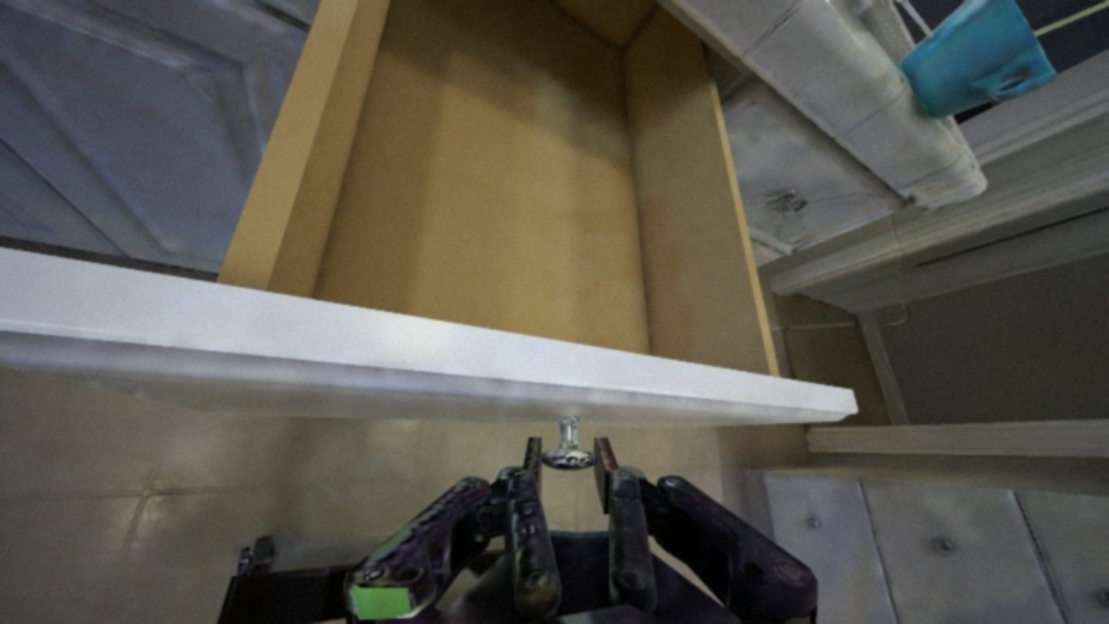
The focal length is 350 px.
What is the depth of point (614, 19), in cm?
42.7
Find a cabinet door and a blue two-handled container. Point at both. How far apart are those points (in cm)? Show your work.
Cabinet door: pixel (61, 221), depth ≈ 52.1 cm
Blue two-handled container: pixel (949, 71), depth ≈ 29.8 cm
Offset in the image plane ≈ 106.8 cm
Depth offset = 52.1 - 29.8 = 22.3 cm
Straight-line distance = √(offset in the image plane² + depth offset²) = √(106.8² + 22.3²) = 109.1 cm
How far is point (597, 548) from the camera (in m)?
0.114
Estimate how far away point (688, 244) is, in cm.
30.5
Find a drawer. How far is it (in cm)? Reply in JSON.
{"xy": [520, 139], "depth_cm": 31.7}
